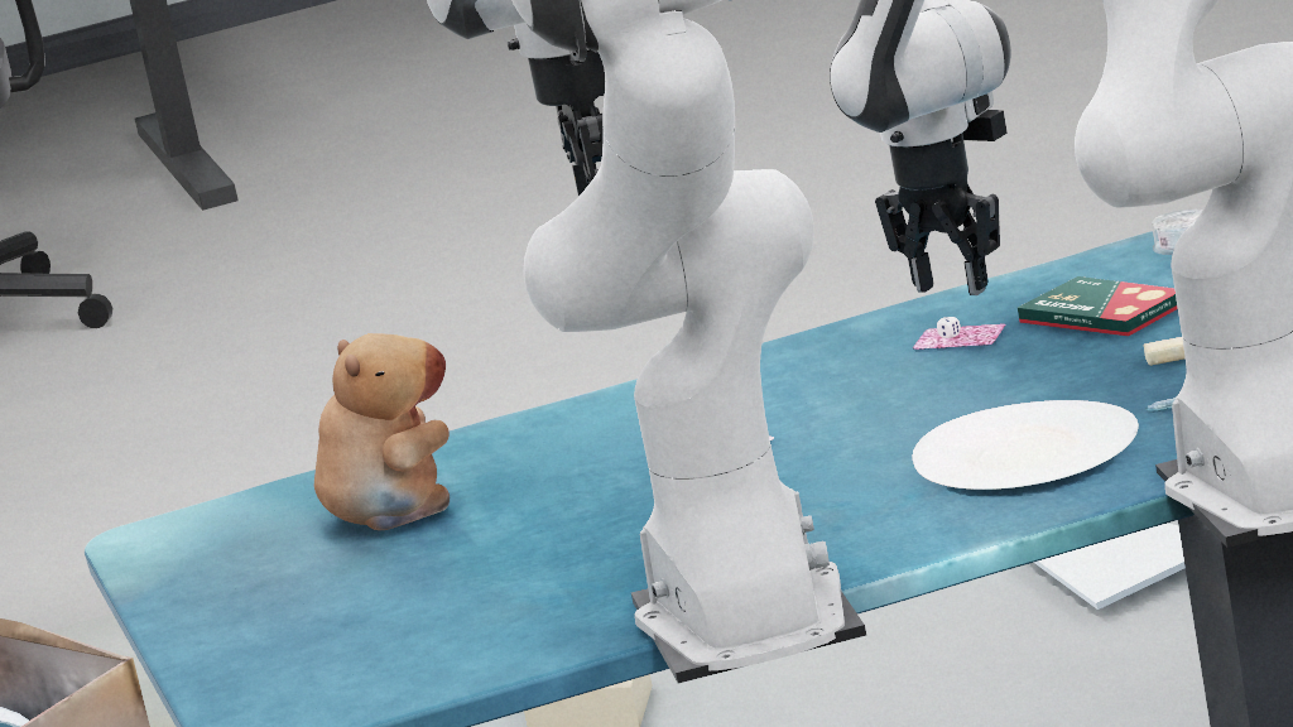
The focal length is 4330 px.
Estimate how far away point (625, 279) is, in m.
3.695
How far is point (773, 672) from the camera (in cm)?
553.5
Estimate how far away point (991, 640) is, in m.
5.500
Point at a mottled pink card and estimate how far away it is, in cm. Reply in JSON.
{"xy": [991, 330], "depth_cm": 443.2}
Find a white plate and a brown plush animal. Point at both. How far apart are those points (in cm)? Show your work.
White plate: pixel (1037, 455), depth: about 407.8 cm
Brown plush animal: pixel (384, 441), depth: about 419.2 cm
Gap across the image: about 62.1 cm
Depth gap = 419.2 - 407.8 = 11.4 cm
Straight-line distance = sqrt(gap across the image^2 + depth gap^2) = sqrt(62.1^2 + 11.4^2) = 63.1 cm
